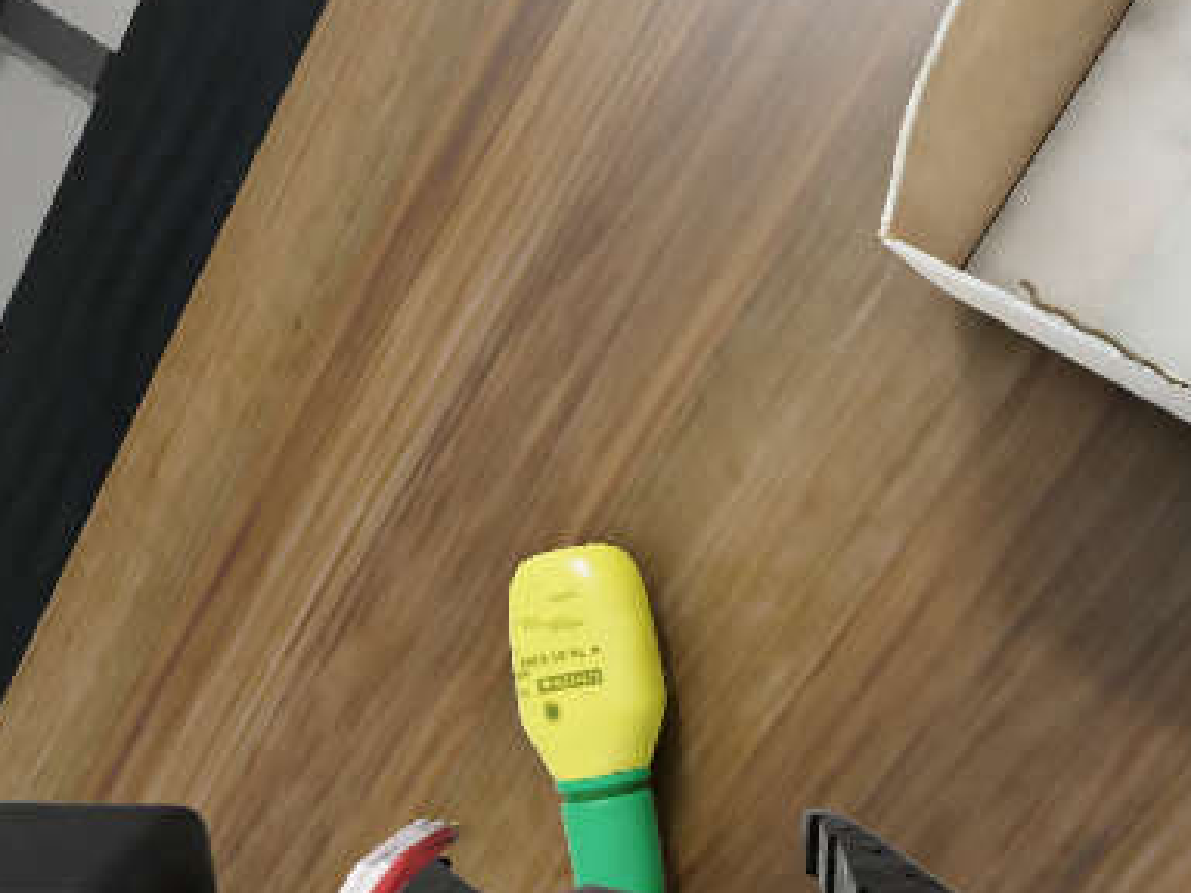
(1) Find the distance between the yellow bottle located at (572, 630) and the camera.
1) 27 inches 2) 10 inches 3) 16 inches 4) 45 inches
Solution: 2)
(2) is the yellow bottle located at (572, 630) thinner than 3 inches across
1) No 2) Yes
Solution: 2)
